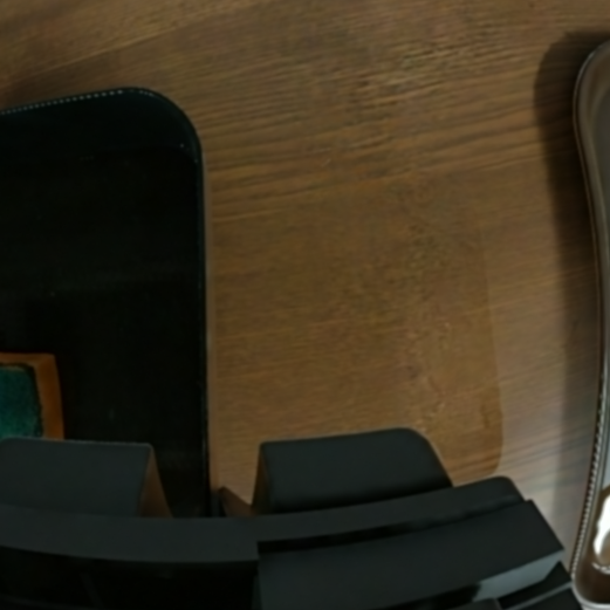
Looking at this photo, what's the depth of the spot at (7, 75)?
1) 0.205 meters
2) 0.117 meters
1)

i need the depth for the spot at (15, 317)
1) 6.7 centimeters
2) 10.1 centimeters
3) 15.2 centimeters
3)

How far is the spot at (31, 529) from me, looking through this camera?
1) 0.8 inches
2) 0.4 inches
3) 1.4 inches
3)

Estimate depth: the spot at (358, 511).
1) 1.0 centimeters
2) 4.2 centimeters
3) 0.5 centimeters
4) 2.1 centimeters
2)

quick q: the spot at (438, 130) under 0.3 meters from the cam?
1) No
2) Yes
2)

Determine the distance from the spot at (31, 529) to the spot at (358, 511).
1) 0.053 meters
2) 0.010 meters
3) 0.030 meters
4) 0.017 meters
3)

